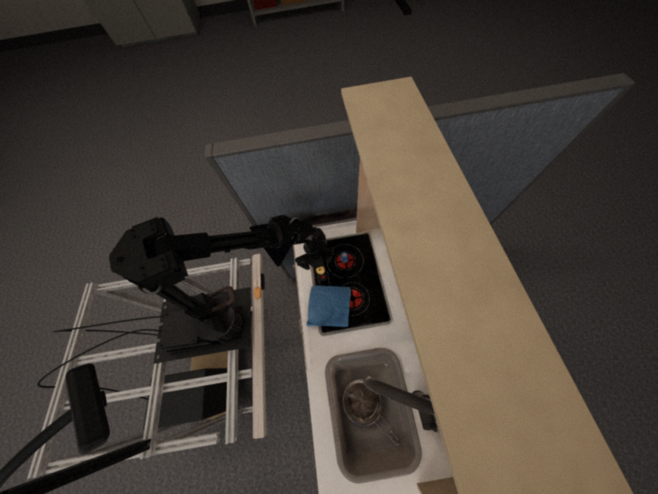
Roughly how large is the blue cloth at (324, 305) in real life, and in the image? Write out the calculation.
Physical size ≈ 11.2 cm
Edges: (308, 305), (349, 307)
Size in pixels = √((349 - 308)² + (307 - 305)²) = 41 px
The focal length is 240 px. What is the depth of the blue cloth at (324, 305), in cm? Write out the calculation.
Distance from the camera = focal length × physical size / size in pixels = 240 × 11.2 / 41 = 65.6 cm
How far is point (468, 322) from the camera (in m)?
0.219
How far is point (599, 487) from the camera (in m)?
0.167
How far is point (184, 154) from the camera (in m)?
1.903
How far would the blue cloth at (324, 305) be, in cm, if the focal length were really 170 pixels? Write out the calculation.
Distance from the camera = focal length × physical size / size in pixels = 170 × 11.2 / 41 = 46.4 cm
